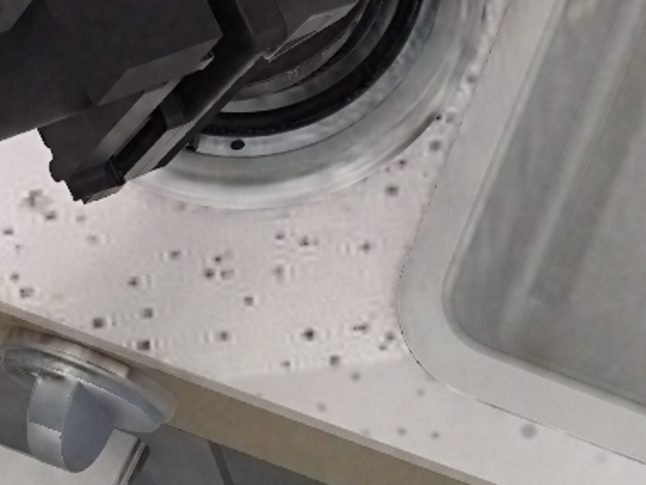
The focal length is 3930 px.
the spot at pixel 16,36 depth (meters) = 0.94
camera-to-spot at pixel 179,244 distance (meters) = 1.11
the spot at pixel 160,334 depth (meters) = 1.10
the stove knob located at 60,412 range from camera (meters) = 1.13
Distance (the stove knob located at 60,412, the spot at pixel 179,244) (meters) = 0.07
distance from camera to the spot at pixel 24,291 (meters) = 1.11
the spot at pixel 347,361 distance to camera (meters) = 1.09
